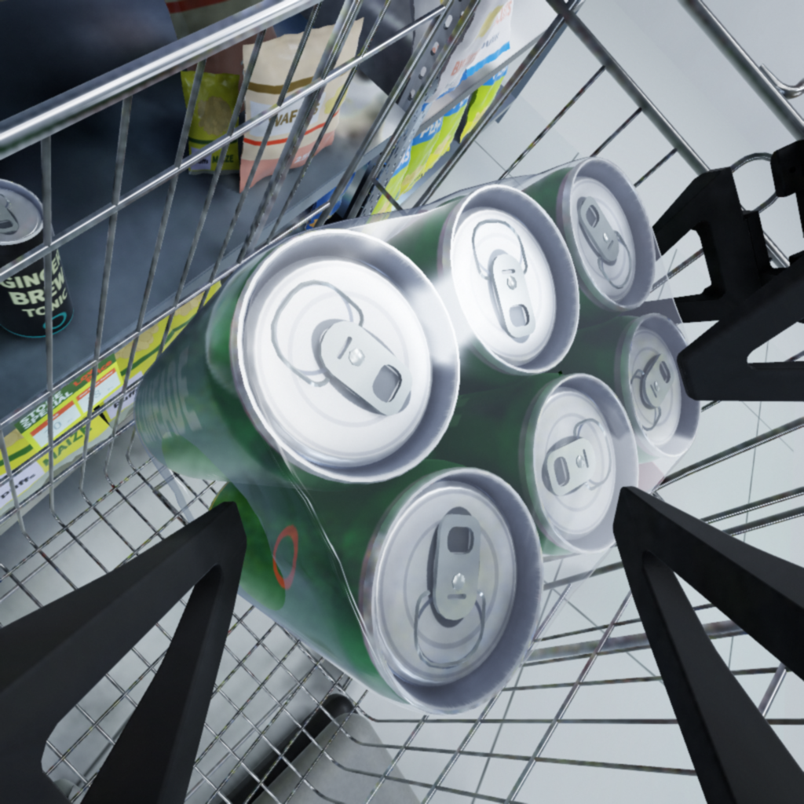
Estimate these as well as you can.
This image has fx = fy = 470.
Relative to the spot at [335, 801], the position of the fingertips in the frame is higher.
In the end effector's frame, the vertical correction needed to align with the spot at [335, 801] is 0.387 m down.
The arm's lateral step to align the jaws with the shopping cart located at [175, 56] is 0.083 m left.
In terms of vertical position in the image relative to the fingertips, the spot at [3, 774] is further down.
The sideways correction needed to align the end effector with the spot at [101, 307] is 0.155 m left.
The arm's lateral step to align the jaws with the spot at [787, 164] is 0.149 m right.
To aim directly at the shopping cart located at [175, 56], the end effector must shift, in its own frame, up.
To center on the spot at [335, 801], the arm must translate left.
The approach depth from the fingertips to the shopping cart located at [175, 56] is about 0.105 m.
